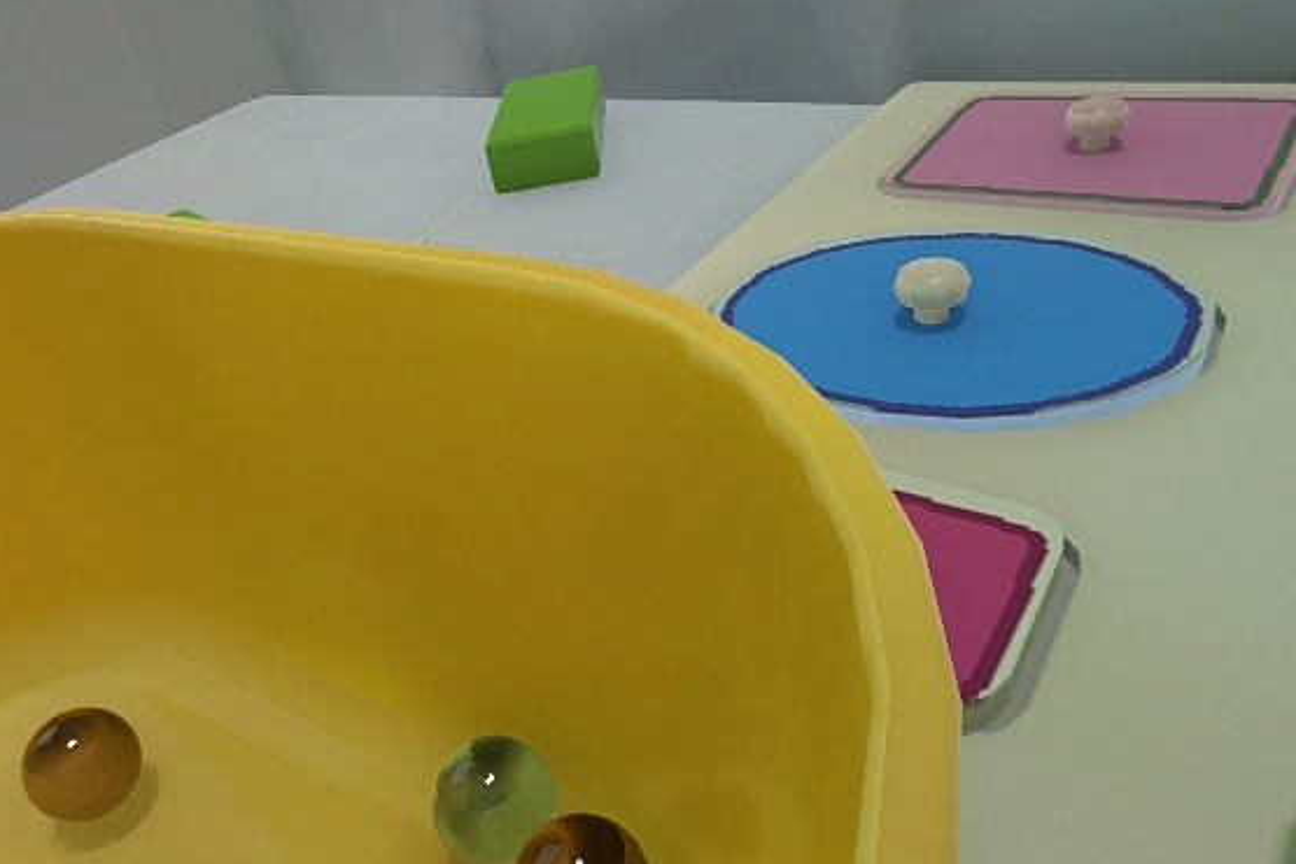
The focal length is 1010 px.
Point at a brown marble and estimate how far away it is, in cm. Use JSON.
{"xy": [96, 760], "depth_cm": 11.4}
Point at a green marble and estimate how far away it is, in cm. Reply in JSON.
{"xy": [518, 795], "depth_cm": 9.7}
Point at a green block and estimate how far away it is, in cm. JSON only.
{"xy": [539, 122], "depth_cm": 26.9}
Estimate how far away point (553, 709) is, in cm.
10.1
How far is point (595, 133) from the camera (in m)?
0.266
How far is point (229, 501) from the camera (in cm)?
12.4
